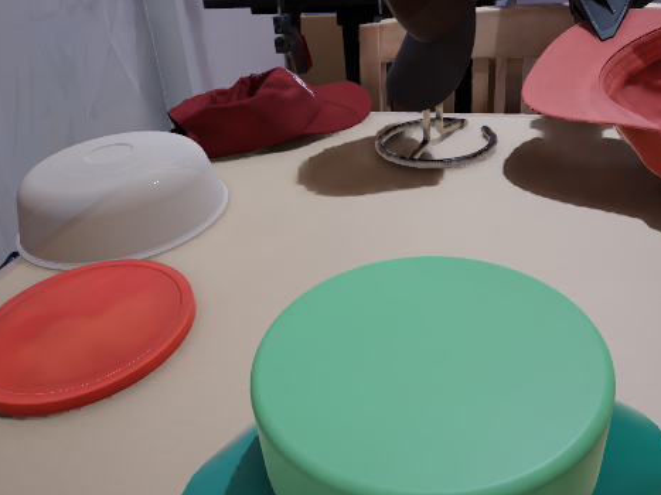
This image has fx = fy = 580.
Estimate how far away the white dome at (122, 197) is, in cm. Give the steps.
Real size ≈ 18.3 cm
Edge pixels: (17, 213), (223, 183)
Size in the image = √((223 - 17)² + (213 - 183)²) = 208 px
Depth = focal length × real size / size in the image = 580 × 18.3 / 208 = 51.0 cm
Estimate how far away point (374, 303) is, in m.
0.105
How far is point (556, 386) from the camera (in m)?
0.084
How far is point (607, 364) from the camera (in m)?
0.087
